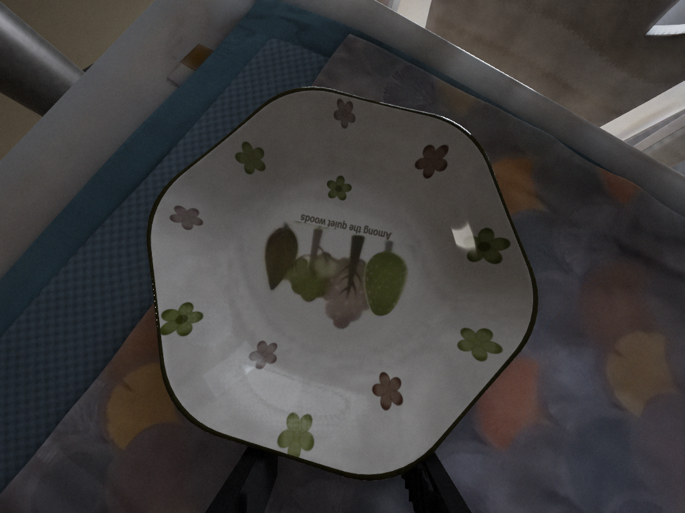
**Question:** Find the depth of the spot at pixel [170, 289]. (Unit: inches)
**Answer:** 4.8in

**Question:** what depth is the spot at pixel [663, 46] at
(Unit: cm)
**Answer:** 20.1cm

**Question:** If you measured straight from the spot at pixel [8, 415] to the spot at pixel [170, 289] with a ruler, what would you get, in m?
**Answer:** 0.170m

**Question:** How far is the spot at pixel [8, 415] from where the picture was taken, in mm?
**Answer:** 158mm

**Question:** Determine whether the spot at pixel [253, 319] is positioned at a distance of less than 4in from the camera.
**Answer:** No

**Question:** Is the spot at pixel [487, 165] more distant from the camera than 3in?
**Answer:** Yes

